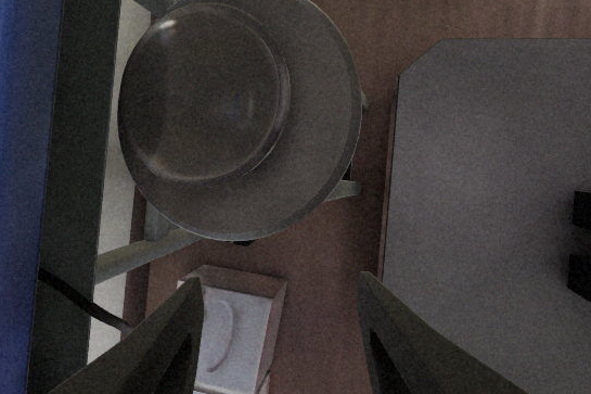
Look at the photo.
From what the wrist cam shows, up or down to be dead-on point 148,68?

up

Point 249,60: lateral and vertical shift needed to align the TCP?

left: 2.4cm; up: 3.4cm

Left or right of the gripper: the bowl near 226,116?

left

Along the gripper's pointing direction, how far is the fingertip plane from the bowl?

22.6cm

